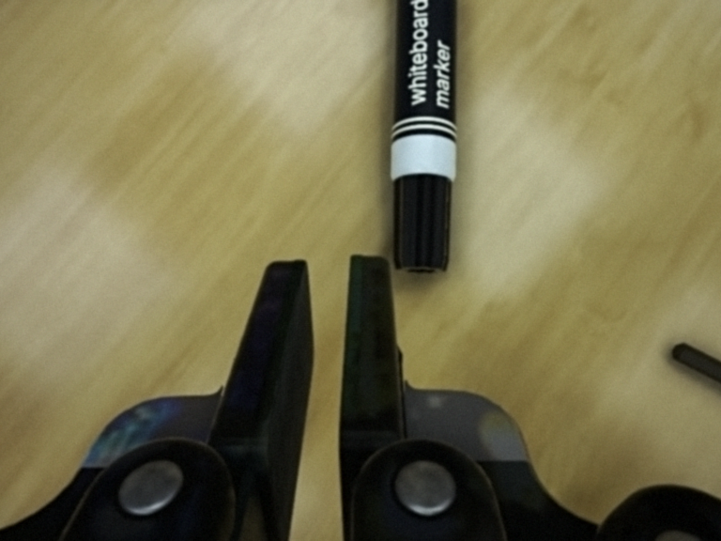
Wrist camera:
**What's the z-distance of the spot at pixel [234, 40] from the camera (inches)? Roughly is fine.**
Estimated at 6 inches.

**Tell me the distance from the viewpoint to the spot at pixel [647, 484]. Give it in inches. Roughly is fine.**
6 inches or so.

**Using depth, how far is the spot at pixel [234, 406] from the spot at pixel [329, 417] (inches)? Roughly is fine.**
The distance is about 4 inches.

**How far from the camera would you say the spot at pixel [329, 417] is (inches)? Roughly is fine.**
The spot at pixel [329, 417] sits about 6 inches away.

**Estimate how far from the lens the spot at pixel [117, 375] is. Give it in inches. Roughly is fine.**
Close to 6 inches.

